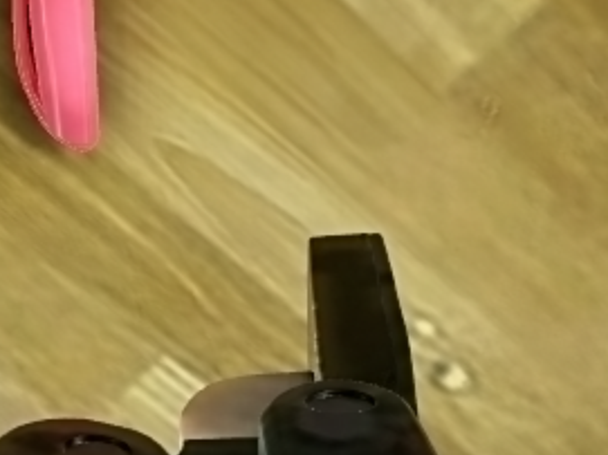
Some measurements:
Depth reading at the spot at (250, 357)? Roughly is fine. Use a full sentence.
Relative to the camera, the spot at (250, 357) sits at a depth of 35 cm.

Of the spot at (104, 272) and the spot at (362, 451), which lies nearer to the camera? Use a full sentence.
Between the spot at (104, 272) and the spot at (362, 451), the one closer to the camera is the spot at (362, 451).

Compute the depth of the spot at (61, 198) in camera coordinates. Roughly is fine. Use a full sentence.
In this image, the depth of the spot at (61, 198) is roughly 33 cm.

I'd like the distance from the camera to the spot at (304, 256). Roughly is fine. Use a full sentence.
The estimated depth of the spot at (304, 256) from the camera is 34 cm.

depth from camera for the spot at (288, 290)
Roughly is fine. Use a full sentence.
The spot at (288, 290) has a depth from the camera of 34 cm.

